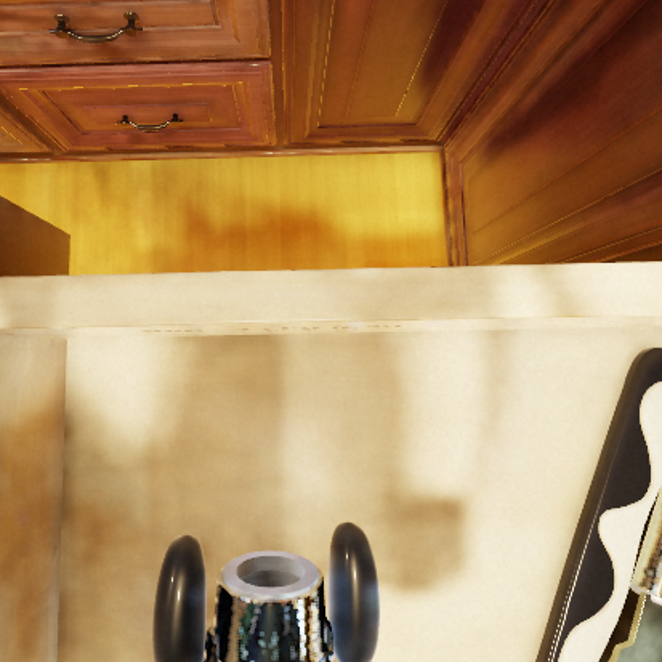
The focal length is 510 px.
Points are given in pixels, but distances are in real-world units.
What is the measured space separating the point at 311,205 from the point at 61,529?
2.785 feet

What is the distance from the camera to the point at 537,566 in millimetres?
216

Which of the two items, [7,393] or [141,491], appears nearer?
[7,393]

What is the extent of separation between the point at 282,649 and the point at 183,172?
3.170 feet

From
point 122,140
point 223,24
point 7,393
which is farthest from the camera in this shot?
point 122,140

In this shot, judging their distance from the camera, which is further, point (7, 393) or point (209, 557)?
point (209, 557)

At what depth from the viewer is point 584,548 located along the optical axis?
21.0cm

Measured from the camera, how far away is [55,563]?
19.6cm

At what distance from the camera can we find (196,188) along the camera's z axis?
3.161 feet

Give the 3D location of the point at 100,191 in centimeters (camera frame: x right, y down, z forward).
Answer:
(-45.8, -27.6, 94.6)

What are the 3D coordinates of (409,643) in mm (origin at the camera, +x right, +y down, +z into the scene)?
(28, 119, 210)

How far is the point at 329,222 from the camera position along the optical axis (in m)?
0.983

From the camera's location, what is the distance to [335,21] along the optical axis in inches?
21.82

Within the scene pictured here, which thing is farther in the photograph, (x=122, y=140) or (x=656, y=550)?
(x=122, y=140)

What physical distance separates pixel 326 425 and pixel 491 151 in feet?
1.997

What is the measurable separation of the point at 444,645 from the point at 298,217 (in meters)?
0.847

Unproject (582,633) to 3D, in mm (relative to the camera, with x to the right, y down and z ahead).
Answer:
(90, 109, 207)

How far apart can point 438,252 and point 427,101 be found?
31.2 centimetres

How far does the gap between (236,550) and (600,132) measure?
456mm

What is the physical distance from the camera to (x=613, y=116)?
444mm

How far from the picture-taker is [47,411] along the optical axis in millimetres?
187

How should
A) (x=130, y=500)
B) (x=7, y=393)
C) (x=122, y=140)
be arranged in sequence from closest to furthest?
1. (x=7, y=393)
2. (x=130, y=500)
3. (x=122, y=140)

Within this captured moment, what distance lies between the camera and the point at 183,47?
0.560m
